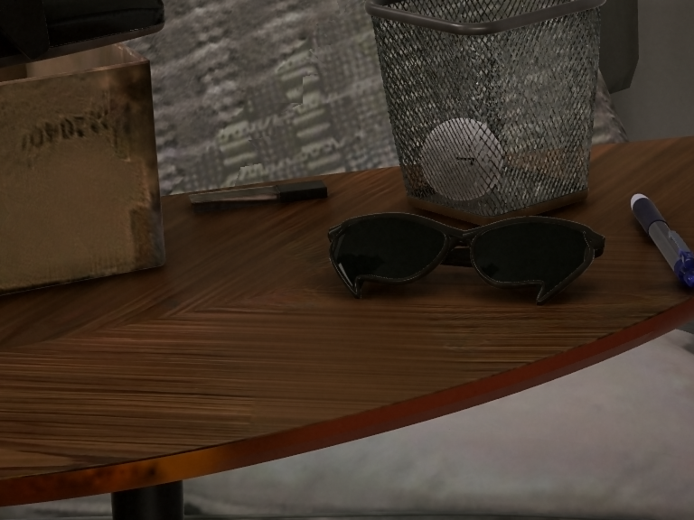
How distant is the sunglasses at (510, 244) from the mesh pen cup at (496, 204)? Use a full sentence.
Going straight from the mesh pen cup at (496, 204) to the sunglasses at (510, 244) covers 0.10 m.
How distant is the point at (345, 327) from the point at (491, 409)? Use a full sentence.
Going straight from the point at (491, 409) to the point at (345, 327) covers 0.62 m.
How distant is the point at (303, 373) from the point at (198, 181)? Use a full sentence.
Going straight from the point at (198, 181) to the point at (303, 373) covers 1.25 m.
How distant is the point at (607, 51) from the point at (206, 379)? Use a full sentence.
Going straight from the point at (206, 379) to the point at (607, 51) covers 1.66 m.
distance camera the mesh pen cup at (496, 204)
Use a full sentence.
The camera is separated from the mesh pen cup at (496, 204) by 1.76 m.
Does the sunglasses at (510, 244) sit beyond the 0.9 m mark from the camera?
yep
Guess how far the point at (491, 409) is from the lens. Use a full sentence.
Along the camera's viewing axis, the point at (491, 409) is 2.25 m out.
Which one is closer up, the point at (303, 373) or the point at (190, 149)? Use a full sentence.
Comparing how far the point at (303, 373) and the point at (190, 149) are from the camera, the nearer is the point at (303, 373).
